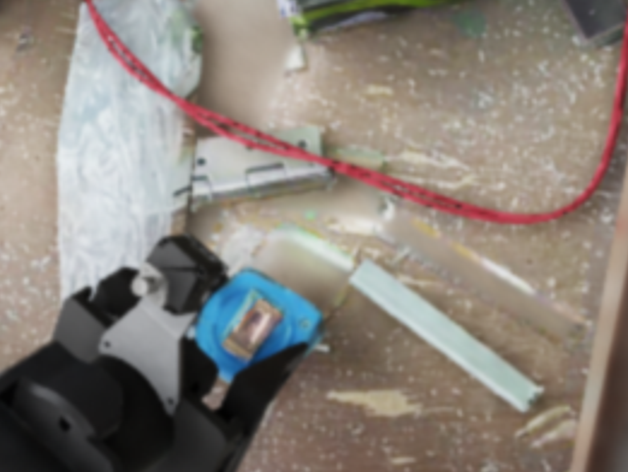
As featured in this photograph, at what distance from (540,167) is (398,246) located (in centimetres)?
8.4

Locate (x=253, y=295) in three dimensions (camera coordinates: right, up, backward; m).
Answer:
(-0.030, -0.029, -0.800)

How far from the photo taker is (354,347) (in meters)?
0.823

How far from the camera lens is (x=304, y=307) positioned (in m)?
0.794

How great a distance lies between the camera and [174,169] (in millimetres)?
845

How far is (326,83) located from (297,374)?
0.161 meters

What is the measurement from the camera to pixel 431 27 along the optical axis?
86.9cm

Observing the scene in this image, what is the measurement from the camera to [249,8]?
88.4 cm

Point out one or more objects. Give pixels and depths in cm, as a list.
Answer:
- pale strip (378, 290): 82.5 cm

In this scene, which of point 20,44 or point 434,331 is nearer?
point 434,331

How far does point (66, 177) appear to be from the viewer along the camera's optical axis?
849mm

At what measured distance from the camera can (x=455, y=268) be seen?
830mm

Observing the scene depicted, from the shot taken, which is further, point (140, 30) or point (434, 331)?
point (140, 30)

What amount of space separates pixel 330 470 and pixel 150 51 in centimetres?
24.6

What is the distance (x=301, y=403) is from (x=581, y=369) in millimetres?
141

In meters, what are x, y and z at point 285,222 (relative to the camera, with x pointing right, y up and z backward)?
(-0.015, 0.007, -0.846)

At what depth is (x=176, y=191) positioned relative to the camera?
2.765 feet
